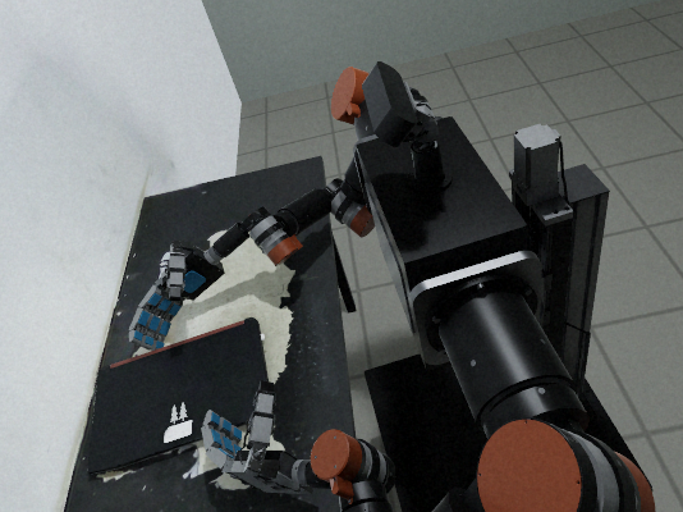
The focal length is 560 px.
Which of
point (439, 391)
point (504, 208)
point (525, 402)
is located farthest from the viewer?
point (439, 391)

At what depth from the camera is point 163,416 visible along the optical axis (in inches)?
48.92

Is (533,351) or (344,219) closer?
(533,351)

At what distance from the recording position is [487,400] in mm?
693

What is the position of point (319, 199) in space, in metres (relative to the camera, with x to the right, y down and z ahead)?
(-0.056, -0.144, 1.416)

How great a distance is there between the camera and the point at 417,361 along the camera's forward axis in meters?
1.655

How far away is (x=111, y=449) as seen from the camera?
1.215 m

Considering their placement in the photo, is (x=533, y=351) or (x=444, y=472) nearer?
(x=533, y=351)

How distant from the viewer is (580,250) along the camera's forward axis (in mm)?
1017

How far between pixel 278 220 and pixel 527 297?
705 millimetres

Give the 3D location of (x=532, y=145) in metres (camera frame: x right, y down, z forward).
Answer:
(0.294, -0.170, 0.853)

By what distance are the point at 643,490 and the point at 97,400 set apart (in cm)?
111.4

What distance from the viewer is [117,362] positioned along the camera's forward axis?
4.497ft

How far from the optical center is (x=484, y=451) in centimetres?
64.1

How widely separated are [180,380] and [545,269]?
82.3cm

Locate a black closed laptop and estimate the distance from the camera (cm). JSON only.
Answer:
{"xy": [155, 393], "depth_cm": 128.8}

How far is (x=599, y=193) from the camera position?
926mm

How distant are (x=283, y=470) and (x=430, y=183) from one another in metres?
0.529
